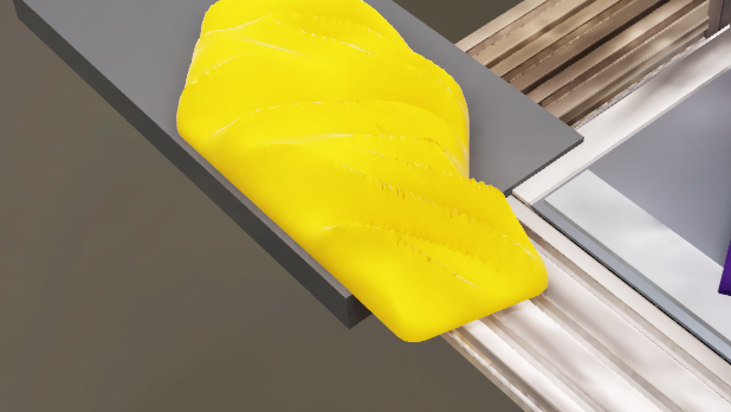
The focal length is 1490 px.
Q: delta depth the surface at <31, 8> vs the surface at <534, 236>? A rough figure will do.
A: 0.15 m
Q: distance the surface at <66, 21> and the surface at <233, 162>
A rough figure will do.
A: 0.21 m
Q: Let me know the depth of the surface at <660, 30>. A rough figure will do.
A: 1.02 m
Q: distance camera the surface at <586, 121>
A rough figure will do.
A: 0.95 m
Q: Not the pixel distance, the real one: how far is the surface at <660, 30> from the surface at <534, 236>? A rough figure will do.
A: 0.20 m
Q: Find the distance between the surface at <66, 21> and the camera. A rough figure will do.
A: 1.04 m
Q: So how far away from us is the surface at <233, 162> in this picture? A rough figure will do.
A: 0.91 m
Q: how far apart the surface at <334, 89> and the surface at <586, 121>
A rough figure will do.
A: 0.16 m
